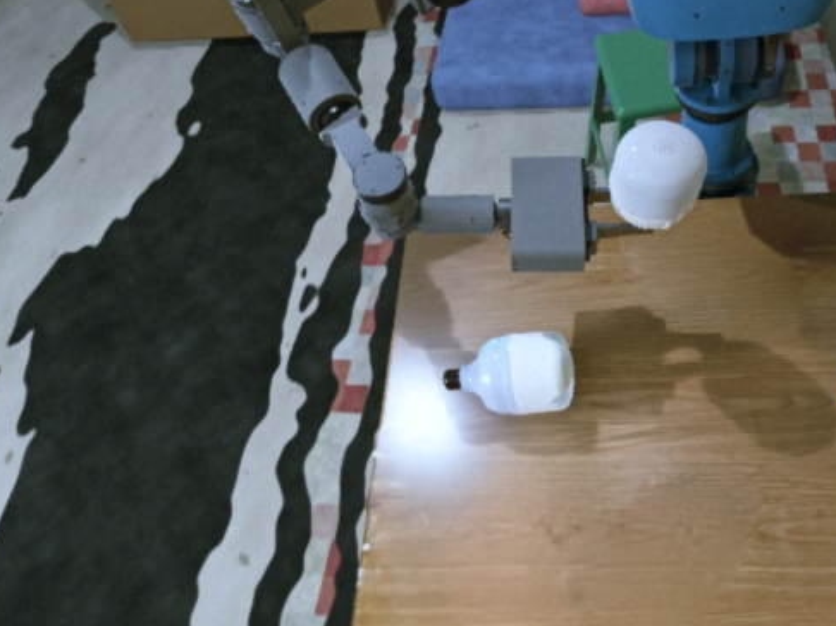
How wide is the white led bulb at (546,377), so I know how far to open the claw, in inches? Leave out the unit.
Answer: 3.4
longest dimension the white led bulb at (546,377)
I need it in inches. Leave out the unit.
Answer: 6.3
How broad is the large white led bulb at (640,167), in inches? Leave out the unit.
Answer: 3.6
The white led bulb at (546,377) is how far from the camera, in inches? Leave out the unit.
Answer: 35.4
